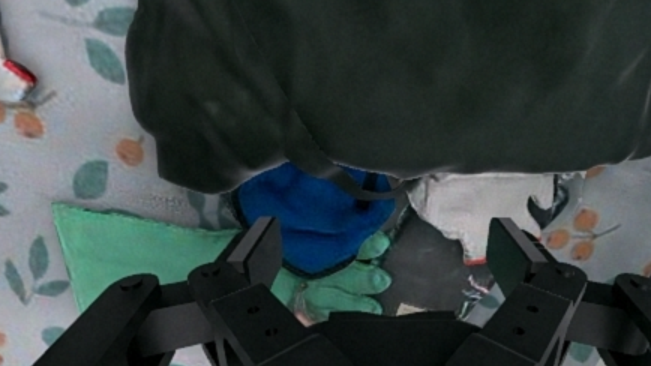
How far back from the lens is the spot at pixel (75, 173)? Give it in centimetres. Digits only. 33.3
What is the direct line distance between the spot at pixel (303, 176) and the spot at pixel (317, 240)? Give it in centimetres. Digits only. 5.8
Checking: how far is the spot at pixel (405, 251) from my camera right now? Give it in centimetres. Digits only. 30.1
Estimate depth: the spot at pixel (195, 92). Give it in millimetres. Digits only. 235
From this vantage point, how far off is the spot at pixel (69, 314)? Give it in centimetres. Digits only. 38.4
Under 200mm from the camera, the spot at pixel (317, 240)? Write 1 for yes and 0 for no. 0
